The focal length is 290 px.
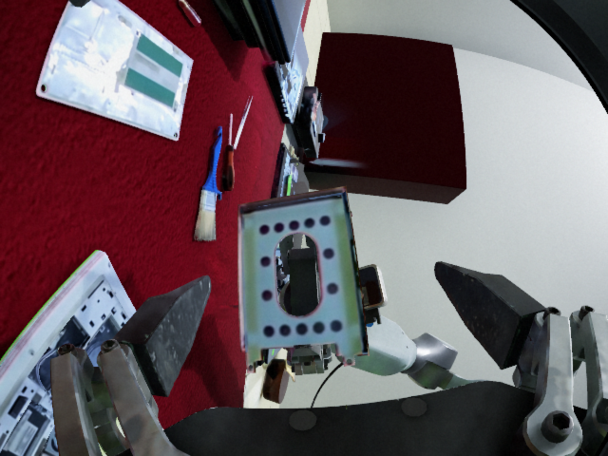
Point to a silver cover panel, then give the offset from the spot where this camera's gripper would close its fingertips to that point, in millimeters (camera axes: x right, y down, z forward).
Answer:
[86,59], offset (-204, -169, 45)

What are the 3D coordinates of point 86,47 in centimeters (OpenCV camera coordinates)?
(-19.5, -16.2, 17.4)

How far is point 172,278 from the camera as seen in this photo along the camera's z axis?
38.4 cm

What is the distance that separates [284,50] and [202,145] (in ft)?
0.707

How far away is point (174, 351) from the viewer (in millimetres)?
79

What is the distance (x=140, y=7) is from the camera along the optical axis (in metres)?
0.221

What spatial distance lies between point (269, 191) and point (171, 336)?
0.728 metres

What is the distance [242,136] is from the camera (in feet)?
1.867

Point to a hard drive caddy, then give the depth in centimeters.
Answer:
[339,285], 16.7 centimeters

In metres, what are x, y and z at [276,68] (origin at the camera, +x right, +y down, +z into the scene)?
(-0.063, -0.373, 0.613)

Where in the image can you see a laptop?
[248,5]

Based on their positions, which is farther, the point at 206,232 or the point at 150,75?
the point at 206,232

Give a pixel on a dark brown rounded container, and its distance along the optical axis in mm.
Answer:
[275,392], 929 mm

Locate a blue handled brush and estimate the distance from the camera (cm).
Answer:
[208, 228], 45.3 cm

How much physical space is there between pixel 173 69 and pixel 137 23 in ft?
0.287

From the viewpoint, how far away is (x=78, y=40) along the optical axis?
162 mm

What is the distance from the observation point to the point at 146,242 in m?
0.322

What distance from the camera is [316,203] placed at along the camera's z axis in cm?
18.9

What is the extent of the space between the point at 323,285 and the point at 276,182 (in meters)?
0.664

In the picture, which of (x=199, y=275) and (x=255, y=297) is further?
(x=199, y=275)

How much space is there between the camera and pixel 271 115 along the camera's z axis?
723 millimetres
